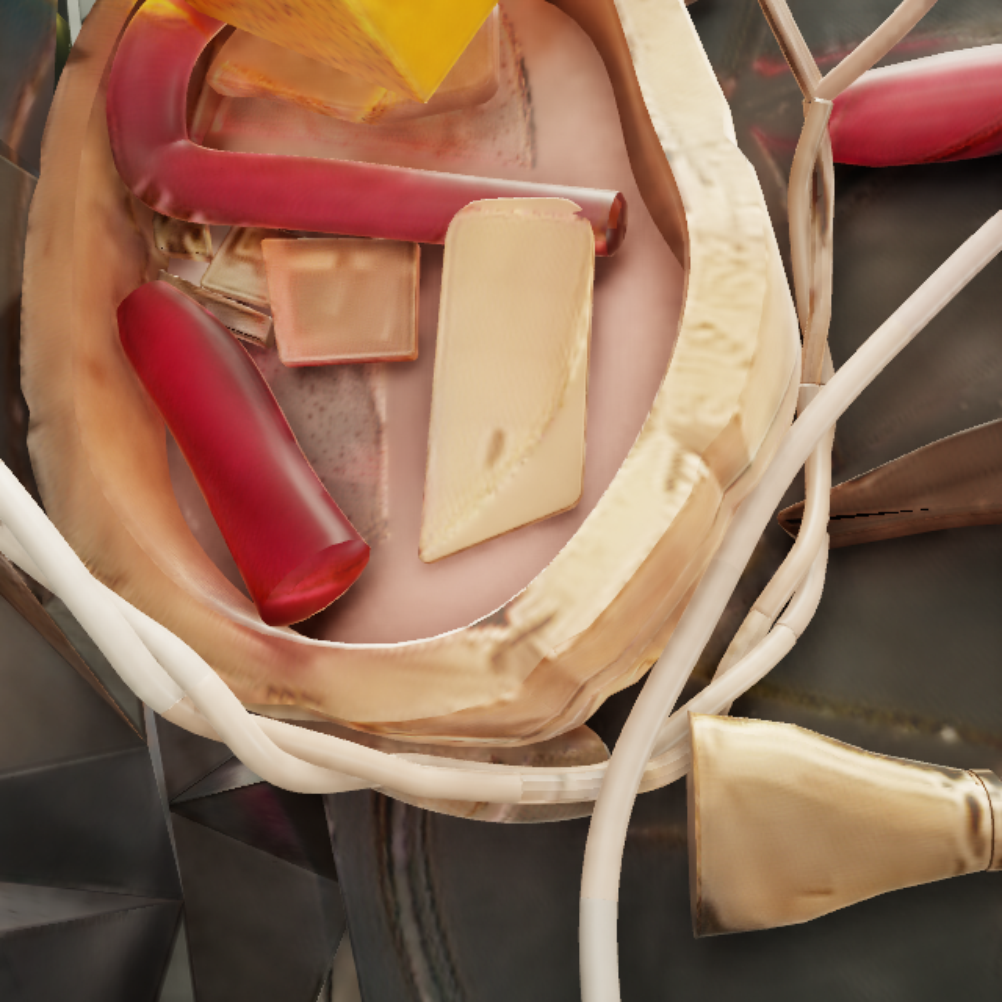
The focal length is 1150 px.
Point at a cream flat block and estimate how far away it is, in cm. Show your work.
Pixel: (528, 351)
Endpoints: (499, 536), (528, 197)
Apparent span = √((528 - 499)² + (536 - 197)²) = 340 px
Actual span ≈ 5.0 cm
Depth = focal length · actual span / apparent span = 1150 · 5.0 / 340 = 16.9 cm
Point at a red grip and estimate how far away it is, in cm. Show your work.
Pixel: (288, 570)
Endpoints: (190, 469), (286, 420)
Apparent span = √((286 - 190)² + (469 - 420)²) = 108 px
Actual span ≈ 1.6 cm
Depth = focal length · actual span / apparent span = 1150 · 1.6 / 108 = 17.0 cm
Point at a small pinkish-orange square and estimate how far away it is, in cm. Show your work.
Pixel: (381, 298)
Endpoints: (271, 303), (419, 300)
Apparent span = √((419 - 271)² + (303 - 300)²) = 148 px
Actual span ≈ 2.5 cm
Depth = focal length · actual span / apparent span = 1150 · 2.5 / 148 = 19.4 cm
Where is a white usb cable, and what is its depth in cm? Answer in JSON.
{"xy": [771, 489], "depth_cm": 15.5}
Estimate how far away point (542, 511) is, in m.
0.160
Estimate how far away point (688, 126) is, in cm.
15.8
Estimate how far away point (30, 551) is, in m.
0.115
